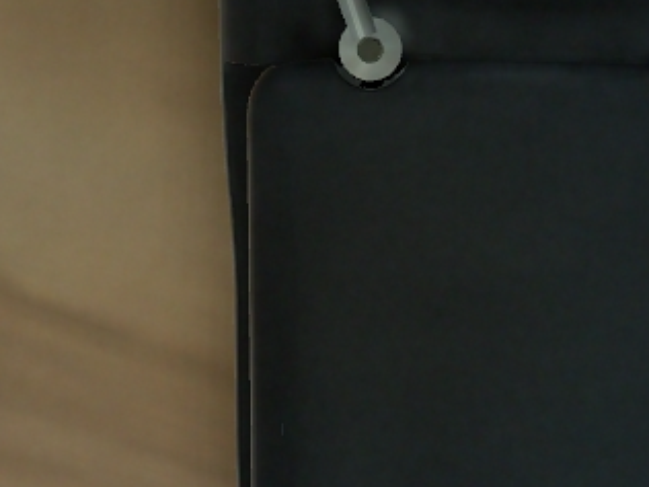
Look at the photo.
**Question:** Is it more than 30 cm from the camera to point x=578, y=307?
A. No B. Yes
**Answer:** A

**Question:** Depth check: which is nearer the camera, point x=105, y=44 or point x=344, y=214?
A. point x=344, y=214 B. point x=105, y=44
**Answer:** A

**Question:** What's the range from the camera to point x=621, y=111?
A. 21.5 cm B. 13.7 cm
**Answer:** B

**Question:** Roughly how far is point x=105, y=44 from point x=270, y=103 in the actual scene?
A. 1.1 cm B. 5.9 cm C. 3.4 cm D. 1.9 cm
**Answer:** C

**Question:** How far does point x=530, y=200 lie from the point of view of this shot?
A. 2.4 cm B. 14.1 cm C. 7.8 cm D. 4.4 cm
**Answer:** B

**Question:** Let me know whether point x=440, y=46 is farther from the camera than 30 cm.
A. No B. Yes
**Answer:** A

**Question:** What's the distance to point x=270, y=103 from the camera position?
A. 14.3 cm B. 7.4 cm C. 52.2 cm D. 27.3 cm
**Answer:** A

